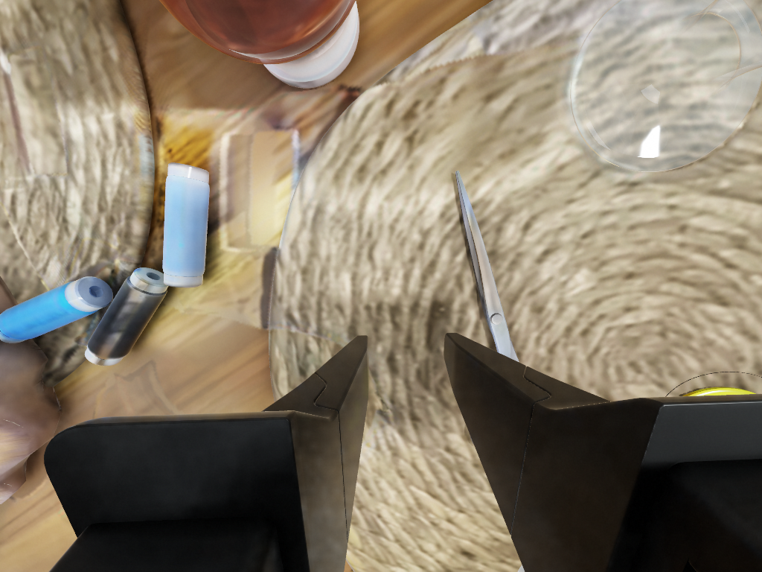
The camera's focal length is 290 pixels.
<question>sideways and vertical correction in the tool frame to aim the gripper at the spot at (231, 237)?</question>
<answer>In the gripper's frame, pointing the fingers straight at the spot at (231, 237) calls for a shift of 83 millimeters to the left and 35 millimeters up.</answer>
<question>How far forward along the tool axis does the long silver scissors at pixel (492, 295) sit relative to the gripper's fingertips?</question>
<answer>Roughly 25 millimeters ahead of the tips.</answer>
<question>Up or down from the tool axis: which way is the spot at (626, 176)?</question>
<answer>For pointing at the spot at (626, 176), the required vertical shift in the end effector's frame is up.</answer>
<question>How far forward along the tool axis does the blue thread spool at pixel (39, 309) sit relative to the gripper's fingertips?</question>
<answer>Roughly 32 millimeters ahead of the tips.</answer>
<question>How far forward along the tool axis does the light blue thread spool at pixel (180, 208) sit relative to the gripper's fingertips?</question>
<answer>Roughly 38 millimeters ahead of the tips.</answer>
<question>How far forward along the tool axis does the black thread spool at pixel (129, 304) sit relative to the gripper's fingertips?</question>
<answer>Roughly 34 millimeters ahead of the tips.</answer>
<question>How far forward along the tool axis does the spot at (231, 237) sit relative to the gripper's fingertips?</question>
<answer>Roughly 52 millimeters ahead of the tips.</answer>
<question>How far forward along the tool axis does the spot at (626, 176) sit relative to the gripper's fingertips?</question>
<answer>Roughly 32 millimeters ahead of the tips.</answer>
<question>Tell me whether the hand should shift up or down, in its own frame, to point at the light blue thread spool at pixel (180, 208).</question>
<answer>The gripper should go up.</answer>
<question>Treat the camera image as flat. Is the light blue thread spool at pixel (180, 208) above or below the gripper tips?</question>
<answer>In the camera image, the light blue thread spool at pixel (180, 208) is above the gripper tips.</answer>
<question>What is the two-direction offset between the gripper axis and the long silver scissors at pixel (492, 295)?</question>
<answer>Go 42 millimeters to the right and 12 millimeters up.</answer>
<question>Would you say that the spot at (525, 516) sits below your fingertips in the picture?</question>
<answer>Yes.</answer>
